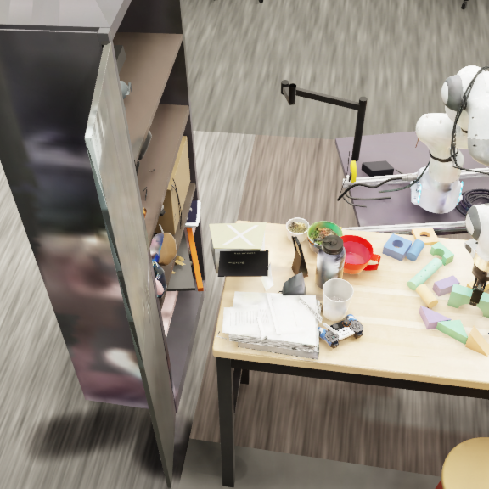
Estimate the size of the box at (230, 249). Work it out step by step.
Real size ≈ 19.0 cm
Edges: (211, 250), (264, 249)
Apparent size = √((264 − 211)² + (250 − 249)²) = 53 px
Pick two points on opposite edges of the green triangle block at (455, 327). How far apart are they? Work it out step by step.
Real size ≈ 8.1 cm
Edges: (443, 321), (466, 334)
Apparent size = √((466 − 443)² + (334 − 321)²) = 26 px
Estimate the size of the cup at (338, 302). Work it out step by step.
Real size ≈ 14.1 cm
Edges: (338, 278), (338, 320)
Apparent size = 320 − 278 = 42 px
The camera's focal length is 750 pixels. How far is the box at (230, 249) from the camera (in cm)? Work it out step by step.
Depth = focal length × real size / apparent size = 750 × 19.0 / 53 = 268.9 cm
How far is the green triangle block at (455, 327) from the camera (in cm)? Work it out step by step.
Depth = focal length × real size / apparent size = 750 × 8.1 / 26 = 233.7 cm
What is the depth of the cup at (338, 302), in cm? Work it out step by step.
Depth = focal length × real size / apparent size = 750 × 14.1 / 42 = 251.8 cm
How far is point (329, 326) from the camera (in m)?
2.42
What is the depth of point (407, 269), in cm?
264.0
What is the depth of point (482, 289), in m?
2.34
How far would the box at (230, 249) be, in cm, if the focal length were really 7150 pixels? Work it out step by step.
Depth = focal length × real size / apparent size = 7150 × 19.0 / 53 = 2563.2 cm
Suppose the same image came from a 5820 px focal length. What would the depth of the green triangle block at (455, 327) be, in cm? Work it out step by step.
Depth = focal length × real size / apparent size = 5820 × 8.1 / 26 = 1813.2 cm
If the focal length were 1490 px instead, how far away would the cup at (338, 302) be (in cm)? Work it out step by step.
Depth = focal length × real size / apparent size = 1490 × 14.1 / 42 = 500.2 cm
